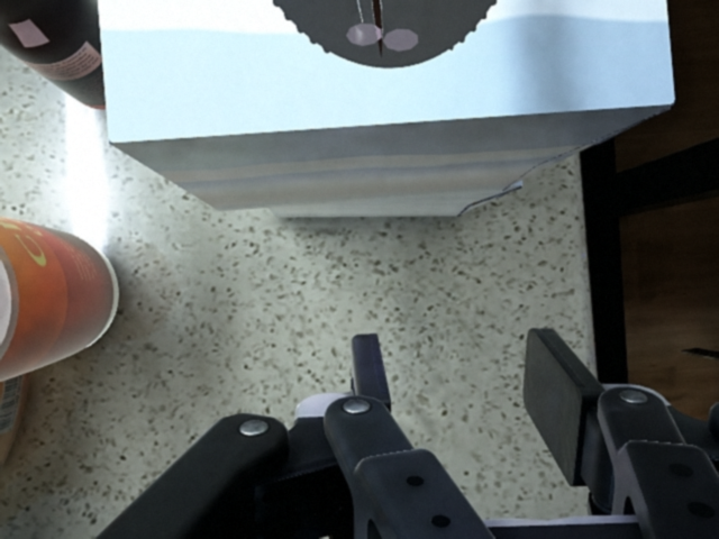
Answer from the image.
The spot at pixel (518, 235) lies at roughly 39.1 centimeters from the camera.
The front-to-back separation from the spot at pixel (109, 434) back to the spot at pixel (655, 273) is 89.7 centimeters.
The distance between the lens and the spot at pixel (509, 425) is 38.9 centimeters.
